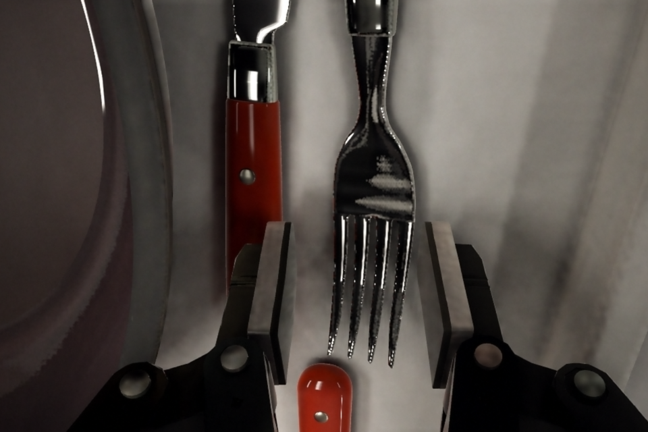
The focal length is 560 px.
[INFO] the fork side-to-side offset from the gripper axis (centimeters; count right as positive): 0.4
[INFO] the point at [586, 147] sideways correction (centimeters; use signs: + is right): 5.9
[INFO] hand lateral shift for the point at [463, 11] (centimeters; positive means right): 2.6
